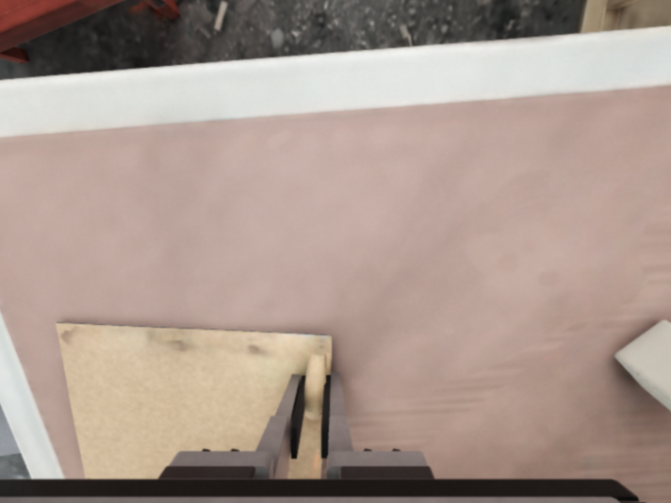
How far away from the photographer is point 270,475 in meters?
0.095

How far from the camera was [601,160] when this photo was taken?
14.7cm

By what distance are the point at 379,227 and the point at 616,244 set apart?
0.348 feet

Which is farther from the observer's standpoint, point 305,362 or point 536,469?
point 536,469

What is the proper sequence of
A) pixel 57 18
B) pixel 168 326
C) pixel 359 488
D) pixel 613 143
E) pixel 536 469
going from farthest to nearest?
pixel 57 18 > pixel 536 469 > pixel 168 326 > pixel 613 143 > pixel 359 488

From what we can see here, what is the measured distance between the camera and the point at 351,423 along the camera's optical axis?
0.187 m

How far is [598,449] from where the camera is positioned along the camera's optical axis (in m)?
0.193

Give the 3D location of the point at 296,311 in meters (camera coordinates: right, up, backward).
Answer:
(-0.019, -0.028, -0.167)

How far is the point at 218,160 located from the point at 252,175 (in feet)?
0.049

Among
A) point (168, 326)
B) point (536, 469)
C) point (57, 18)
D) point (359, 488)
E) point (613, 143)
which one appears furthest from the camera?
point (57, 18)

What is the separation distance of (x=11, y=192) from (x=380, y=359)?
0.588ft

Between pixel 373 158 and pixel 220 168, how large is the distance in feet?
0.208

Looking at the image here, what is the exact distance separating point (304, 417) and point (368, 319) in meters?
0.063

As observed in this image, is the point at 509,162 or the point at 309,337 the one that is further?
the point at 309,337

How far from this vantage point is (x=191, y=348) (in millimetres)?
172

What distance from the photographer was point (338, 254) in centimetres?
15.9

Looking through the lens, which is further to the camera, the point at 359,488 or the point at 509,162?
the point at 509,162

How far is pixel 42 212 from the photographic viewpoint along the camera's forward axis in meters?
0.153

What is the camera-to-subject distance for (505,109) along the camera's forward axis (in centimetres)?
14.0

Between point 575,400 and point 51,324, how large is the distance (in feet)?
0.858

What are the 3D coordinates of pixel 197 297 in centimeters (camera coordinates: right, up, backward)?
(-6.4, -2.1, -16.5)

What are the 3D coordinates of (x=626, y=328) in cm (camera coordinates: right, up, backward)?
(13.9, -3.6, -17.0)

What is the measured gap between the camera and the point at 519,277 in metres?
0.162
